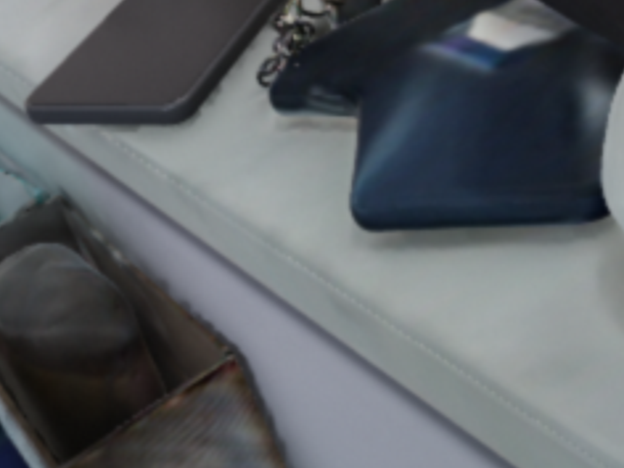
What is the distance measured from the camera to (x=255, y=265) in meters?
0.31

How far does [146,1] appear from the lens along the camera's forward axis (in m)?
0.43

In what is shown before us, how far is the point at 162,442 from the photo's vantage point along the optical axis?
396mm

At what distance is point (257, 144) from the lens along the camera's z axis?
33.5cm

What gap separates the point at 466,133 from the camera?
0.29 metres

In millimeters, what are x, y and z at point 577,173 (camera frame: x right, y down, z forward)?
(64, -15, 263)

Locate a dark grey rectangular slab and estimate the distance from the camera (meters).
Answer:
(191, 6), 0.410 meters

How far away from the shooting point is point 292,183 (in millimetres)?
313

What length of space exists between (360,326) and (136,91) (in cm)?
14.0

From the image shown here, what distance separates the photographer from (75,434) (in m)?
0.47

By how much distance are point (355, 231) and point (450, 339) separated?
52 millimetres

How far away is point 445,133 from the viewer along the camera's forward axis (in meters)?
0.29

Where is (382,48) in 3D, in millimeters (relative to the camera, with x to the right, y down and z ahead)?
(22, -59, 335)
